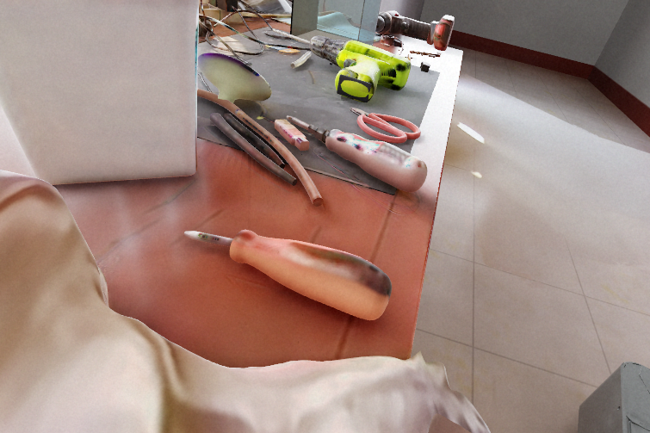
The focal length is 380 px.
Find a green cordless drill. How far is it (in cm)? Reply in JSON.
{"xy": [345, 55], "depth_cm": 63.5}
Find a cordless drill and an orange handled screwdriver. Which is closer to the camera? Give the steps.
Cordless drill: pixel (439, 39), depth ≈ 103.3 cm
Orange handled screwdriver: pixel (333, 280), depth ≈ 21.9 cm
Compare the depths: 21.9 < 103.3
Closer: orange handled screwdriver
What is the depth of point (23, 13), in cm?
21.2
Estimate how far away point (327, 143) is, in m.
0.410
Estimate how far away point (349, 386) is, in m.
0.185
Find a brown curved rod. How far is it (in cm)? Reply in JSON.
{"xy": [226, 104], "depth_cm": 44.0}
